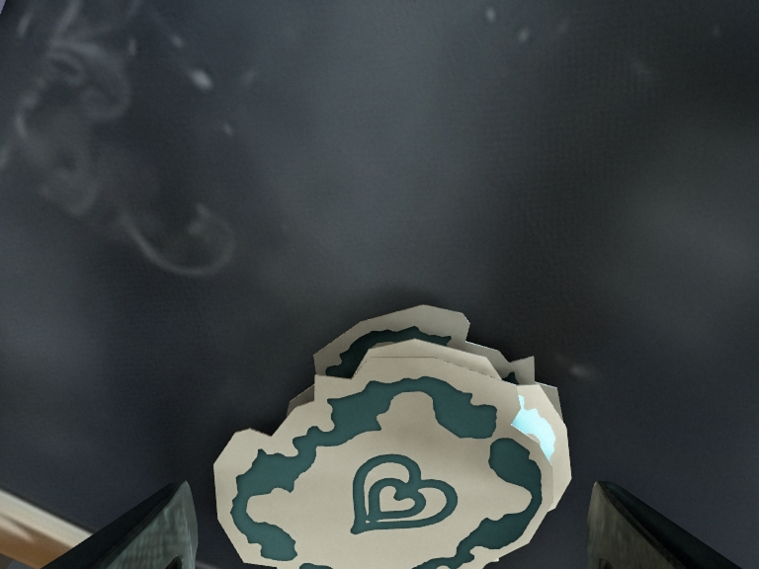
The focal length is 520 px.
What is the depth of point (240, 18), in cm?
7.8
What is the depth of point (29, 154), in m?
0.086
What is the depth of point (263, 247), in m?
0.091
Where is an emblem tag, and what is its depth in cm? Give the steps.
Pixel: (471, 504)
Endpoints: (214, 462), (550, 462)
Apparent size = 550 - 214 = 336 px
Physical size ≈ 6.4 cm
Depth = focal length * physical size / apparent size = 520 * 6.4 / 336 = 9.9 cm
